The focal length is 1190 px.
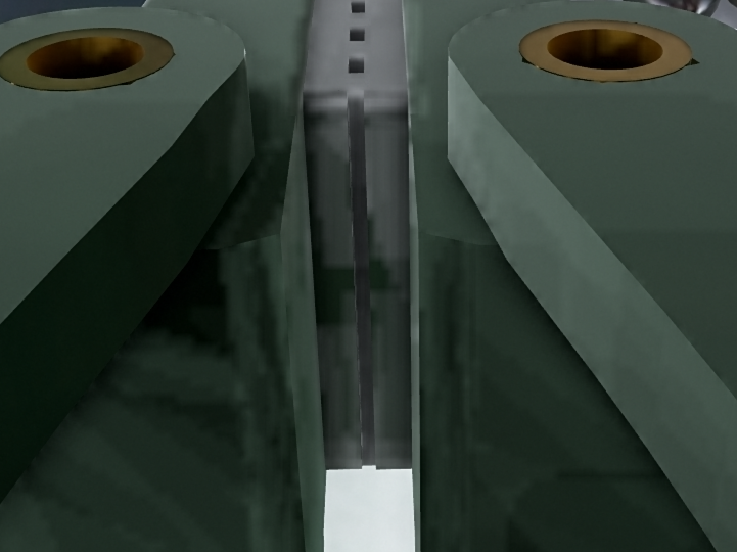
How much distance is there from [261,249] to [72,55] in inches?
0.42

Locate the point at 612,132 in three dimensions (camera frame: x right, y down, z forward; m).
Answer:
(0.007, -0.004, 0.035)

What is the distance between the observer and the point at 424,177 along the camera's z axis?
4.4 cm

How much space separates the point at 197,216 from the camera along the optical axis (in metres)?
0.038

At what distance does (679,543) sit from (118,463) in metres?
0.022

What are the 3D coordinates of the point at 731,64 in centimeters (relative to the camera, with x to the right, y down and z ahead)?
(1.2, -0.7, 4.0)

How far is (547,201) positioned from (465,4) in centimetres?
2.9

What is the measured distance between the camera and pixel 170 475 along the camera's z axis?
0.044 m

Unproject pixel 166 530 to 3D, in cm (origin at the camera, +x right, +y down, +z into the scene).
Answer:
(-0.8, 1.0, 4.6)

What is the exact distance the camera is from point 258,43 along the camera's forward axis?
0.184 feet

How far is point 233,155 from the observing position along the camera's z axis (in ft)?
0.136

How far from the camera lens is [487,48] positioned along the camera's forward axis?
1.64 inches

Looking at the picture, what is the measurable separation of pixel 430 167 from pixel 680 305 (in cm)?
1.8

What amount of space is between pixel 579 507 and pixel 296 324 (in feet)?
0.043

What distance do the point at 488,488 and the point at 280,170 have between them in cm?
1.4

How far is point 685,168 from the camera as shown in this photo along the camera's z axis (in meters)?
0.033

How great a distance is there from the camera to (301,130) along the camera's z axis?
51mm

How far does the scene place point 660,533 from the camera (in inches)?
1.80
